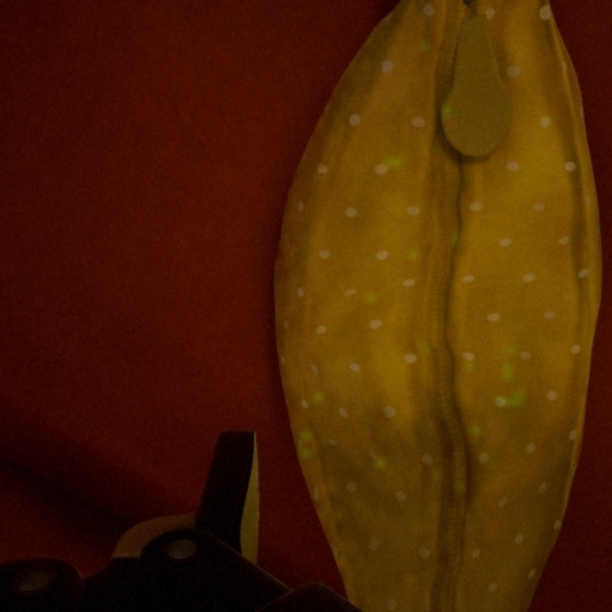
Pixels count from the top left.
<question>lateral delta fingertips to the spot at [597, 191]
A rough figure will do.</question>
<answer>Right 0.05 m.</answer>
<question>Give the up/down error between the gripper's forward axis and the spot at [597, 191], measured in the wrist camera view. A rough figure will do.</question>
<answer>Up 0.04 m.</answer>
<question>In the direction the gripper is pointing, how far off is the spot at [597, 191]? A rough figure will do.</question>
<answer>0.07 m.</answer>
